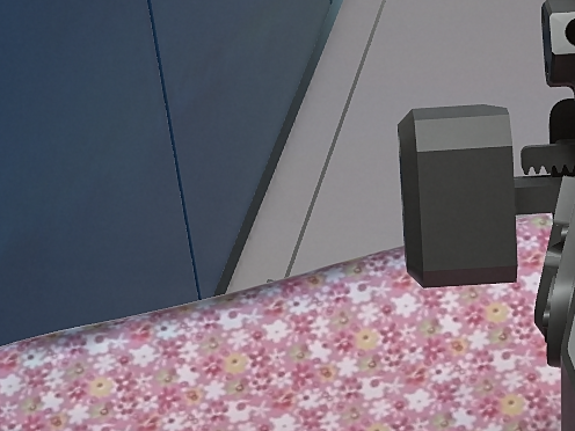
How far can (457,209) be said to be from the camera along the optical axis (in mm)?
807

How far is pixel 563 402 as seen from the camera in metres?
0.643

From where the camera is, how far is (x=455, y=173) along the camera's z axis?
31.63 inches

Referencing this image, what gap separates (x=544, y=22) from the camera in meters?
0.786

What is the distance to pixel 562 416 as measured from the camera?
25.58 inches

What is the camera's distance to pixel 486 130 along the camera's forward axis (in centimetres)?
80.4

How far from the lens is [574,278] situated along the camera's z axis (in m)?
0.655

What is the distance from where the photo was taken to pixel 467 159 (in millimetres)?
802

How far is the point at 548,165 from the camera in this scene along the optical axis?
81.6 cm
